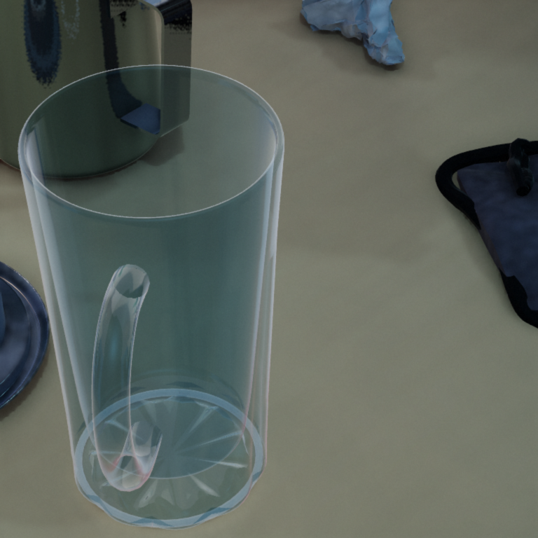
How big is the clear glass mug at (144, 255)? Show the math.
Actual size ≈ 13.4 cm
Endpoints: (129, 525), (155, 65)
Apparent size = √((155 − 129)² + (525 − 65)²) = 461 px
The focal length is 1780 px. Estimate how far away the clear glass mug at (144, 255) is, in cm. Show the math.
Depth = focal length × actual size / apparent size = 1780 × 13.4 / 461 = 51.7 cm
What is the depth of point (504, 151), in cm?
65.6
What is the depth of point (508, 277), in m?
0.60
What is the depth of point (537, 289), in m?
0.60
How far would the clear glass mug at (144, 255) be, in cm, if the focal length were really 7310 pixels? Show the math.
Depth = focal length × actual size / apparent size = 7310 × 13.4 / 461 = 212.5 cm
